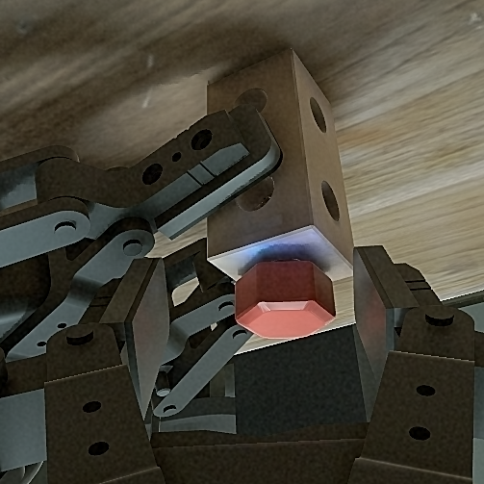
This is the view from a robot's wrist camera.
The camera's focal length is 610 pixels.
What does the red screw seen at column 299, row 307 measure across? about 2.5 cm
Compute the depth of the red screw seen at column 299, row 307 in camera coordinates. about 14.4 cm
